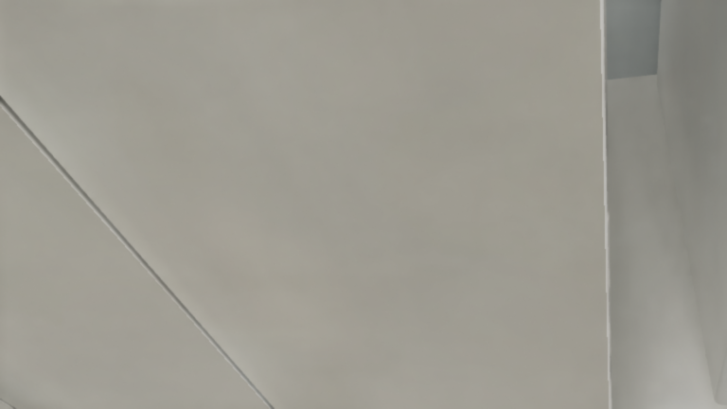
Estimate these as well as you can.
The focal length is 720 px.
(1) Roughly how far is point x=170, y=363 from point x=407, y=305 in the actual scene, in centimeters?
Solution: My estimate is 24.7 centimeters.
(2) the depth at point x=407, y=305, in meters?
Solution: Roughly 0.499 meters from the viewpoint.
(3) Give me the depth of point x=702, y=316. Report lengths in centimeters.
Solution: Around 91.8 centimeters.
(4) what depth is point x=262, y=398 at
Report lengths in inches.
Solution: 26.3 inches or so.
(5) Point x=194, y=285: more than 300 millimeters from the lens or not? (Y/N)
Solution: Y
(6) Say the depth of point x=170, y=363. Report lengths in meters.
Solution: 0.628 meters from the camera.
